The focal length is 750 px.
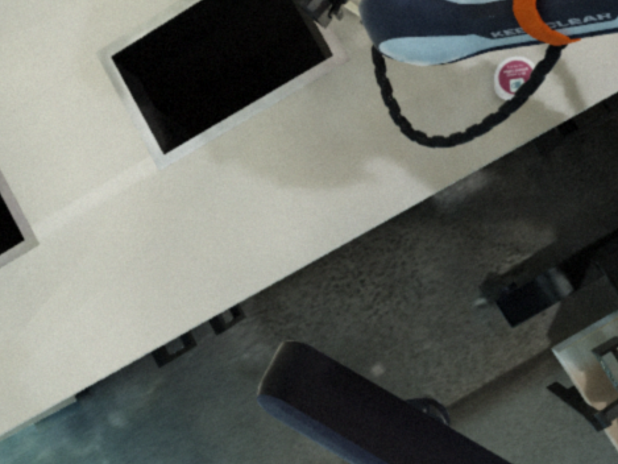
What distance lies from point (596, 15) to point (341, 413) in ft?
1.055

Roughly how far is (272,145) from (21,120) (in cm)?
35.0

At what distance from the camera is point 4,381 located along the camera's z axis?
1003 mm

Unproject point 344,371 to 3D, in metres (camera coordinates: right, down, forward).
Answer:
(0.016, 0.066, 0.354)

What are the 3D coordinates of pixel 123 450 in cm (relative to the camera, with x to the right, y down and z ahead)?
(-47.4, 55.6, 186.2)

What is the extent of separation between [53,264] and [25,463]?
111.0 cm

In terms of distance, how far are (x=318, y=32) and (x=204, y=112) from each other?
74.5 cm

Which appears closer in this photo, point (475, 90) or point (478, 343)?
point (475, 90)

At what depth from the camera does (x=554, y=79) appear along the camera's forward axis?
0.960 metres

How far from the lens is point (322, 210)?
977 mm

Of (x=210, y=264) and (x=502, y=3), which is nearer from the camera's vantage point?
(x=502, y=3)

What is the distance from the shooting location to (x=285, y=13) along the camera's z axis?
1.386 meters

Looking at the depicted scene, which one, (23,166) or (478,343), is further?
(478,343)

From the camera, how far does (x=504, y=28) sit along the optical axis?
0.542 m

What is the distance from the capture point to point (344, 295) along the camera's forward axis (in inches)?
72.09

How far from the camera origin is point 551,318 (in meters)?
1.797

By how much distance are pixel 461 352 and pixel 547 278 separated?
0.865 feet

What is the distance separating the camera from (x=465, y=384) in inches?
71.15

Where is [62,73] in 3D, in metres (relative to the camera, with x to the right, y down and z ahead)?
(-0.337, -0.217, 1.005)

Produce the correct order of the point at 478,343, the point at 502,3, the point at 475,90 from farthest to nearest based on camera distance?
the point at 478,343 > the point at 475,90 > the point at 502,3

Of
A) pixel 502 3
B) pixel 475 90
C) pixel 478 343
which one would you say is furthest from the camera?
pixel 478 343

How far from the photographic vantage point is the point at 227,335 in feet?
6.067

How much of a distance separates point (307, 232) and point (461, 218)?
0.913 metres
